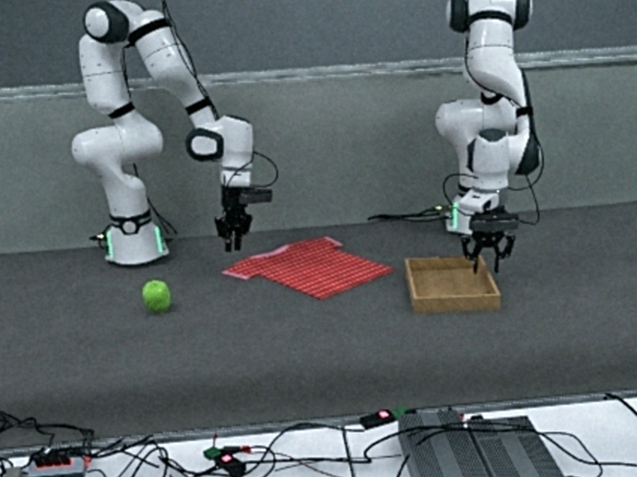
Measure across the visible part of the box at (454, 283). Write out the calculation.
True size ≈ 21.9 cm
Endpoints: (408, 286), (494, 282)
Size in pixels = √((494 - 408)² + (286 - 282)²) = 86 px
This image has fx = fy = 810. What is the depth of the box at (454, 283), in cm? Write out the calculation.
Distance from the camera = focal length · true size / size in pixels = 810 · 21.9 / 86 = 206.3 cm
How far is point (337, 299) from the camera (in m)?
2.115
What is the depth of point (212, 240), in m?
2.601
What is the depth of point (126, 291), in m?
2.241
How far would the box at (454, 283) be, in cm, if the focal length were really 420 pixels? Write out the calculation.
Distance from the camera = focal length · true size / size in pixels = 420 · 21.9 / 86 = 107.0 cm
